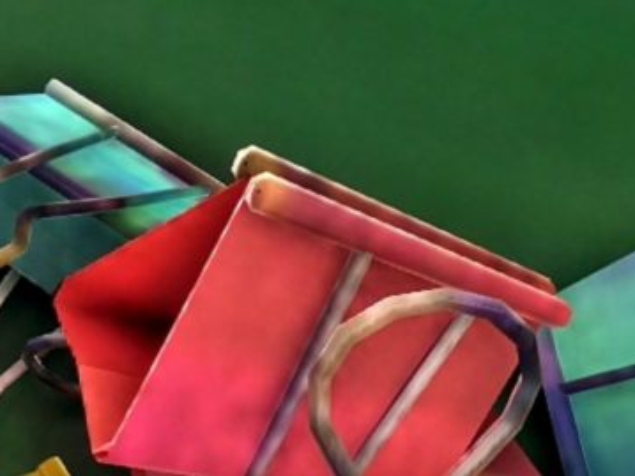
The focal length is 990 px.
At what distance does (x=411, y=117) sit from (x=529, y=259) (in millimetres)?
29

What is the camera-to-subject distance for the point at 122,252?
0.266 feet

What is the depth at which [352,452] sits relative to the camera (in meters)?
0.093

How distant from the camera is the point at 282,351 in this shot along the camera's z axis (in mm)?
82

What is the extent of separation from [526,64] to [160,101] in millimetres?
61

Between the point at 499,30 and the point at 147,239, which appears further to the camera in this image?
the point at 499,30

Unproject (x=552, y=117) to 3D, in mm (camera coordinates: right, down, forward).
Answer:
(37, -19, 161)

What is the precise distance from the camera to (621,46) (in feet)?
0.564

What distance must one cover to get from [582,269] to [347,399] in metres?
0.068

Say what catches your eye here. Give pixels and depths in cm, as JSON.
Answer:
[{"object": "red clip", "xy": [170, 354], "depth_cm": 7.4}, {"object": "teal clip", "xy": [22, 193], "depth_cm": 12.0}]

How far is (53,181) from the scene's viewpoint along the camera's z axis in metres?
0.116

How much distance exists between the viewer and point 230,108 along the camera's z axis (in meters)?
0.152

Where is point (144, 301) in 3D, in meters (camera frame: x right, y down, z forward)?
(-0.016, 0.006, 0.091)

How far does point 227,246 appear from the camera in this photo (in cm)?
7.3

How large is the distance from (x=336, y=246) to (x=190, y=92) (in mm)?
79

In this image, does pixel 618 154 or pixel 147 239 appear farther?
pixel 618 154

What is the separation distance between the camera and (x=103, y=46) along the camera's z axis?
0.155 m

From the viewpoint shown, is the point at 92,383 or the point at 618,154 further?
the point at 618,154
